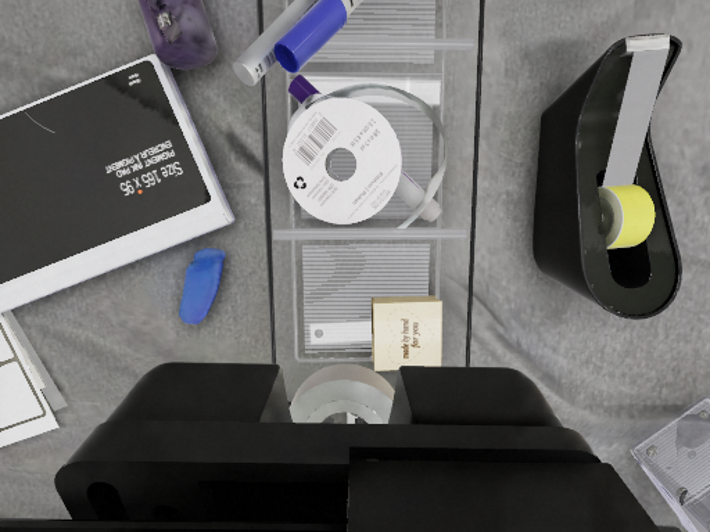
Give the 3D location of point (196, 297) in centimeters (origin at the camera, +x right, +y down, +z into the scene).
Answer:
(-12.2, 2.4, 25.4)

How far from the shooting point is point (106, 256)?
0.783 feet

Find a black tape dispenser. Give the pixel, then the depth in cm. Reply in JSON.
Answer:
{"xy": [605, 146], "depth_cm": 21.1}

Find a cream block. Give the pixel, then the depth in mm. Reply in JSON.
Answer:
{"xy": [400, 334], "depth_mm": 240}

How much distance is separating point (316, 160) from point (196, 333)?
166 millimetres

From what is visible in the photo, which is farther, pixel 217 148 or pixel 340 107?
pixel 217 148

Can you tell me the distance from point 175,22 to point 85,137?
0.329ft

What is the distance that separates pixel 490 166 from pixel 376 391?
0.196 m

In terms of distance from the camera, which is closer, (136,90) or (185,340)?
(136,90)

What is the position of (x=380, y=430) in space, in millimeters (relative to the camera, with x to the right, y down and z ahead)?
(3, 19, 38)

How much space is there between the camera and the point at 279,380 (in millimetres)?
49

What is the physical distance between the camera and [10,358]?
0.259 m

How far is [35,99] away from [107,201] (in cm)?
9.3

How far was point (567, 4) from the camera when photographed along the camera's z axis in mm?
242

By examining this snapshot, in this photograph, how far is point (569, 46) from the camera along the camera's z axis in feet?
0.802

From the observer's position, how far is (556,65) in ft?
0.806

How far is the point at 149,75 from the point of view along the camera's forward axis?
22.3 centimetres

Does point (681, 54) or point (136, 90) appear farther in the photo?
point (681, 54)

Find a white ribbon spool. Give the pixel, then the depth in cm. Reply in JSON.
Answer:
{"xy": [309, 189], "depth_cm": 22.9}

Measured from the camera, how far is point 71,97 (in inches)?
8.78

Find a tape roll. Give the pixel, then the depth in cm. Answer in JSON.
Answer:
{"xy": [626, 229], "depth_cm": 19.8}
